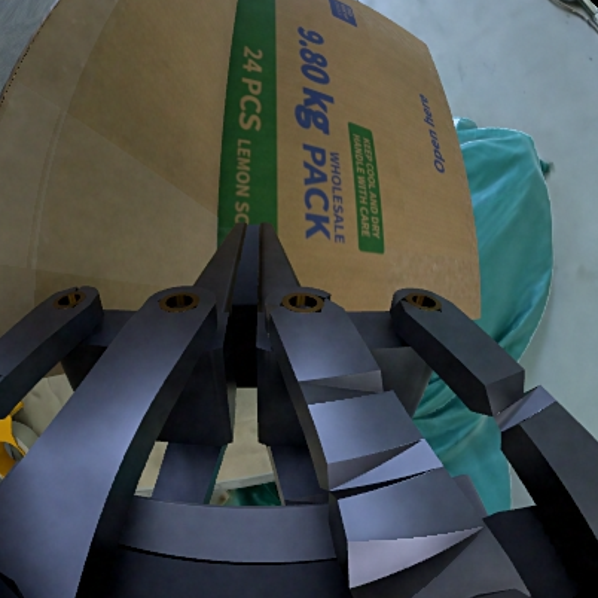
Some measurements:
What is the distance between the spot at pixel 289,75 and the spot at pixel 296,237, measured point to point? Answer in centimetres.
~14.4 centimetres
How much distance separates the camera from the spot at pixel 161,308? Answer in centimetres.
~3.7 centimetres
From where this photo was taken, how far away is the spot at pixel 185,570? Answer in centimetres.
~1.4 centimetres
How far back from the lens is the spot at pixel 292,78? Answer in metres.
~0.198 metres
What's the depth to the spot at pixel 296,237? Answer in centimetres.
~19.4 centimetres
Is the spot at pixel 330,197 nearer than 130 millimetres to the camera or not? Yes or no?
no
